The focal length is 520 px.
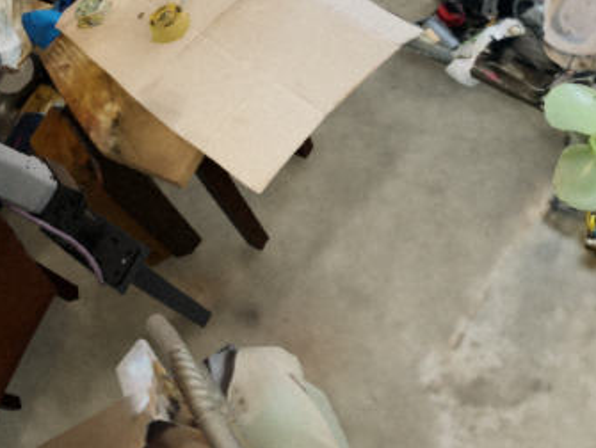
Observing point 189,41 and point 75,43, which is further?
point 75,43

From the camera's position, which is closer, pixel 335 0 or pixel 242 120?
pixel 242 120

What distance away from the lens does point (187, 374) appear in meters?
0.702

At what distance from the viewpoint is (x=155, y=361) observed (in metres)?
0.734

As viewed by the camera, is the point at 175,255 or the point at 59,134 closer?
the point at 59,134

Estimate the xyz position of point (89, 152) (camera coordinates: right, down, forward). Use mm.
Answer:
(-437, -134, 1014)

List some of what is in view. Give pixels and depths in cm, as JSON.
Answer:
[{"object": "green fan blade", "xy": [579, 175], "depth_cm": 113.6}, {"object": "cardboard sheet", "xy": [292, 73], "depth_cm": 85.1}, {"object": "grey corrugated hose", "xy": [180, 361], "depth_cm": 72.3}]

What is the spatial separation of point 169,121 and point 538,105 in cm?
93.0

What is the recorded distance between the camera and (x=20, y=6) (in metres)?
1.581

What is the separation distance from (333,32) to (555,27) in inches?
30.56

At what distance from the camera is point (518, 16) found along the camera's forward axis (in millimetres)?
1281

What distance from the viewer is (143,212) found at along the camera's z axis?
3.548 feet

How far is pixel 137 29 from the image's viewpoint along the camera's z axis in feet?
3.215

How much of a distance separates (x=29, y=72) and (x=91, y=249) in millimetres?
1297

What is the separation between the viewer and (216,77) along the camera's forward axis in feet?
2.890

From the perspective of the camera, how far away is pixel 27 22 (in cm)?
143.2

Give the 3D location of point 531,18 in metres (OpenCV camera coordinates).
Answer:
(0.641, -0.586, 1.270)

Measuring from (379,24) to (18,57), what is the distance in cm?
122.7
